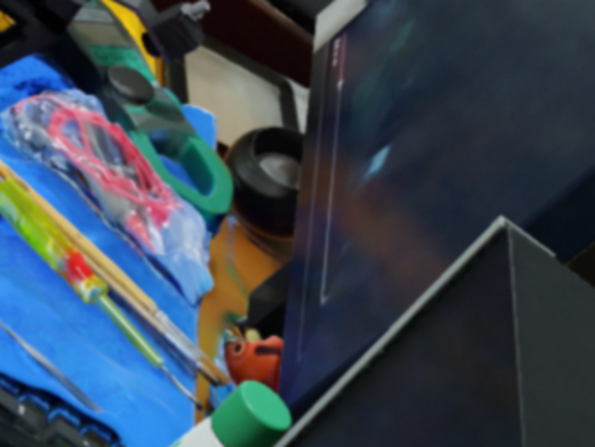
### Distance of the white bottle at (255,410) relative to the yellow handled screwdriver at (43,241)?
44cm

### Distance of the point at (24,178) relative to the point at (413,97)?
24cm

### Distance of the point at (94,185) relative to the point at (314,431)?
41cm

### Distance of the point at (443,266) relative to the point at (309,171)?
28cm

